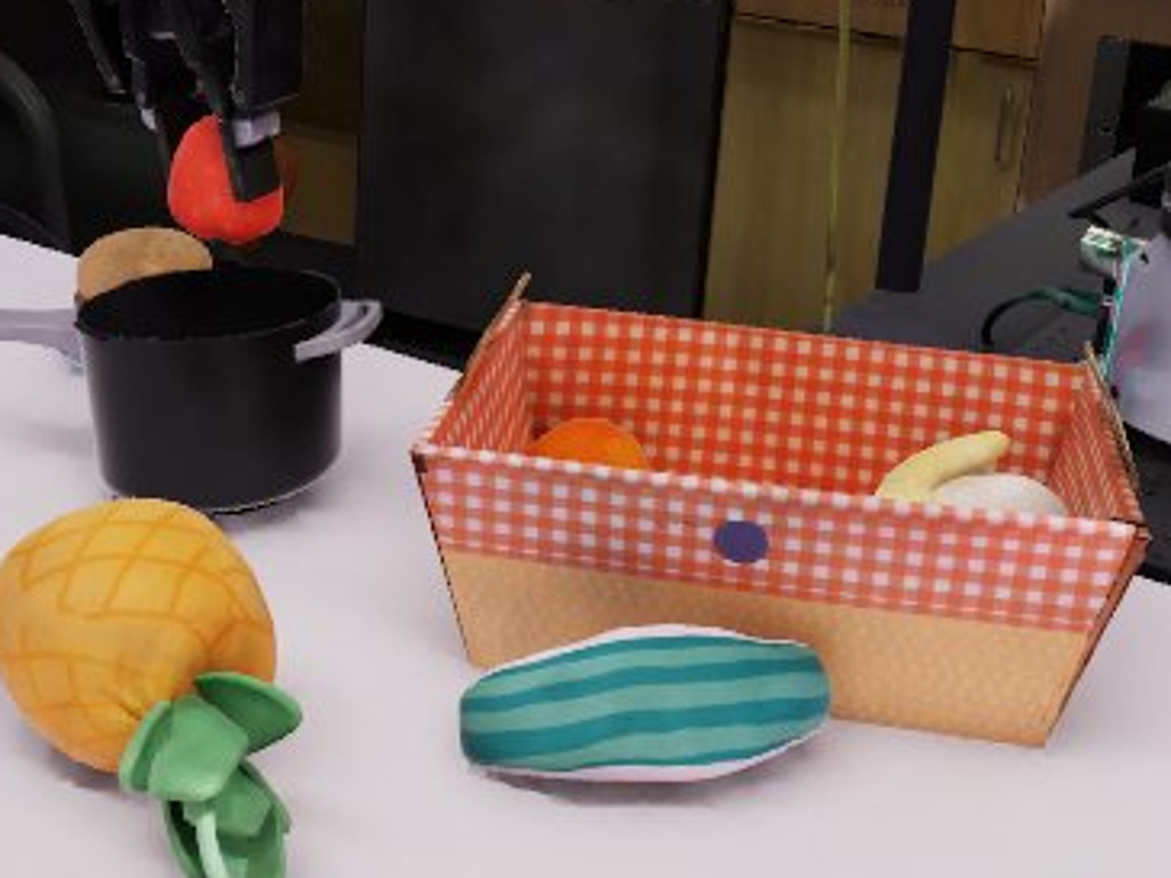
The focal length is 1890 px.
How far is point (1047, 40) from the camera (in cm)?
261.5
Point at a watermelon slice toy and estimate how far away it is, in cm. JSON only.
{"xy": [709, 683], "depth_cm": 64.1}
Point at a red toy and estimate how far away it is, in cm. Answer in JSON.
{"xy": [223, 223], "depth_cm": 80.8}
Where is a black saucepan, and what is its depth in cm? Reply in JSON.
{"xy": [239, 432], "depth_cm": 79.5}
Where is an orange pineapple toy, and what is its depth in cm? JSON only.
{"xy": [191, 654], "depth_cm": 60.5}
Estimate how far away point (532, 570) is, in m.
0.69
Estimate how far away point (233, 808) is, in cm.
56.4
